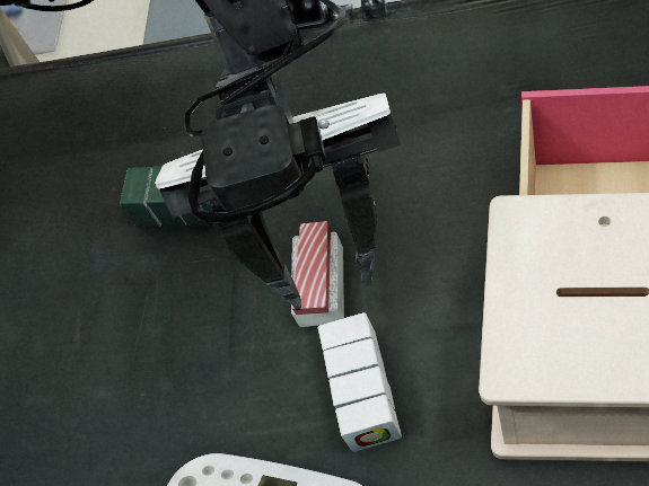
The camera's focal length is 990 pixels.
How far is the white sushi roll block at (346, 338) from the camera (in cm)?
72.0
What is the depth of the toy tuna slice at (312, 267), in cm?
75.7
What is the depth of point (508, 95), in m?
0.845
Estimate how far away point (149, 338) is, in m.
0.788
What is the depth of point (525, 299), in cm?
63.1
